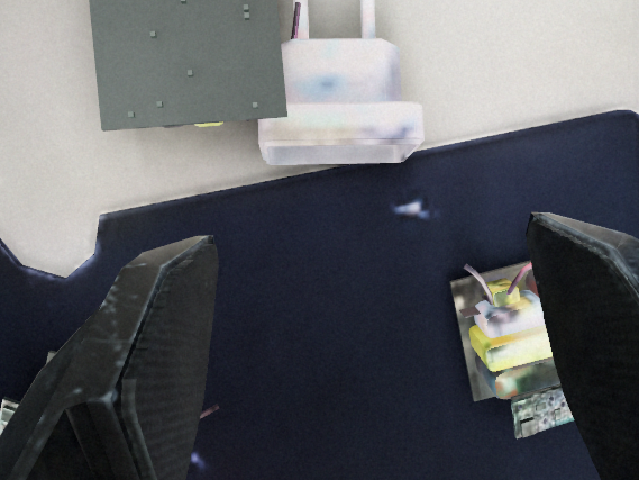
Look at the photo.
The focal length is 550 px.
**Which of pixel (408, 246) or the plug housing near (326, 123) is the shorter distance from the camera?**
The plug housing near (326, 123)

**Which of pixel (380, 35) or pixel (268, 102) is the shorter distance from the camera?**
Pixel (268, 102)

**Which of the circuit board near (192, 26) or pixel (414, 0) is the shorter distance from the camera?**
The circuit board near (192, 26)

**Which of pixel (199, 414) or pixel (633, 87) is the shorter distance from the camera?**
Pixel (199, 414)

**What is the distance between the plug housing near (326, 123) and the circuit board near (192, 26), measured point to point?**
About 4.0 cm

